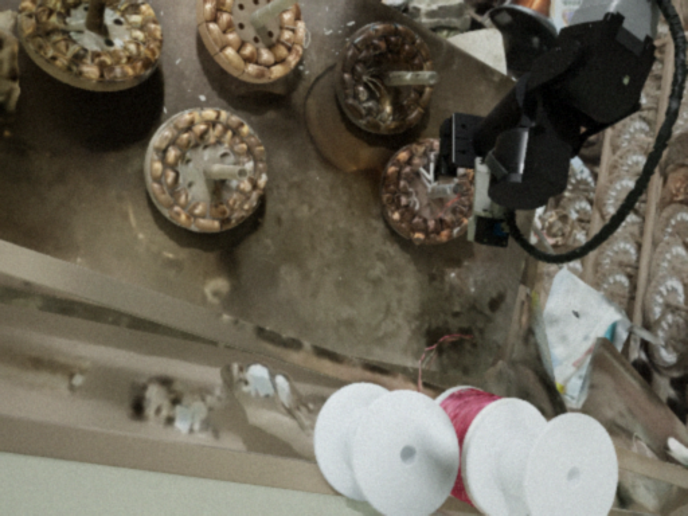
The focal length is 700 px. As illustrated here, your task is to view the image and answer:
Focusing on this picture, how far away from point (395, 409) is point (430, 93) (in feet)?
1.451

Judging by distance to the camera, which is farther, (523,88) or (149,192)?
(149,192)

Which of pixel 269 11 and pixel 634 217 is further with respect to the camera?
pixel 634 217

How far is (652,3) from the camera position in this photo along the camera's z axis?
0.610 m

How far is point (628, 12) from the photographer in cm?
60.2

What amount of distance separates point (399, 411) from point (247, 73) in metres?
0.427

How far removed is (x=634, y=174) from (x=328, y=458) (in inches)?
51.40

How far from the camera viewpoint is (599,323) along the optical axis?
151.4 centimetres

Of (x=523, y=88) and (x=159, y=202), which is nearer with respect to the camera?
(x=523, y=88)

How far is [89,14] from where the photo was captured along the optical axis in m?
0.728

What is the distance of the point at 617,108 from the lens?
0.623m

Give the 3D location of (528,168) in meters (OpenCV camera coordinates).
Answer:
(0.166, -0.080, 0.633)

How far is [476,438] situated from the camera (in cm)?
80.3

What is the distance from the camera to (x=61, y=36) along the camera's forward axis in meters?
0.726

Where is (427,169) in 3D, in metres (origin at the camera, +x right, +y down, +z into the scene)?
(0.114, -0.119, 0.955)

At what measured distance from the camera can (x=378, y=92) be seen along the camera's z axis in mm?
933

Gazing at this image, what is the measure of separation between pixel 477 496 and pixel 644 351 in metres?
0.943
